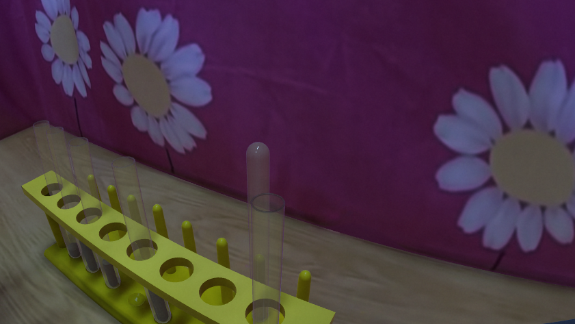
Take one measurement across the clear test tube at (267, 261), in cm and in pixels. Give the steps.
Real span ≈ 1.5 cm
Edge pixels: (251, 261), (282, 261)
Apparent span = 282 - 251 = 31 px
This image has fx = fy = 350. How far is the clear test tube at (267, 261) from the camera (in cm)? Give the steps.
Distance = focal length · real span / apparent span = 350 · 1.5 / 31 = 16.9 cm
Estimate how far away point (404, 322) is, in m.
0.246
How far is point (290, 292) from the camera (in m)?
0.288
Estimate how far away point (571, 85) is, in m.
0.182
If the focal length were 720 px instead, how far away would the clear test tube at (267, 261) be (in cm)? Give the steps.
Distance = focal length · real span / apparent span = 720 · 1.5 / 31 = 34.8 cm
